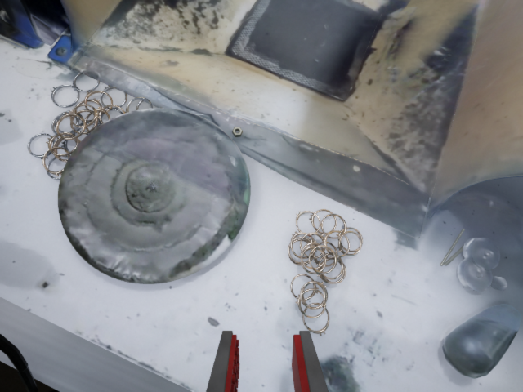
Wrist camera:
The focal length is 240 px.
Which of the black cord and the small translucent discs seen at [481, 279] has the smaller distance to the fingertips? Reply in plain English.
If you compare the black cord and the small translucent discs seen at [481, 279], the one nearest the gripper jaws is the black cord.
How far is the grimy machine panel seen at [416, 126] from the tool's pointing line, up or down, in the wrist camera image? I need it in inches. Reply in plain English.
In the gripper frame, the vertical correction needed to align with the grimy machine panel seen at [416, 126] is 3.8 inches up.
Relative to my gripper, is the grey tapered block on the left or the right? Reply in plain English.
The grey tapered block is positioned to the gripper's right.
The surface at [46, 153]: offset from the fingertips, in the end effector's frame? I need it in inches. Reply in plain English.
The TCP reaches the surface at [46, 153] after a tool-frame translation of 6.2 inches to the left, 3.2 inches up and 3.6 inches forward.
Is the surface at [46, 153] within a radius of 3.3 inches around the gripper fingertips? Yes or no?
No
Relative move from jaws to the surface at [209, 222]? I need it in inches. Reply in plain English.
The three-part move needed to put the fingertips on the surface at [209, 222] is 1.5 inches to the left, 1.5 inches up and 2.5 inches forward.
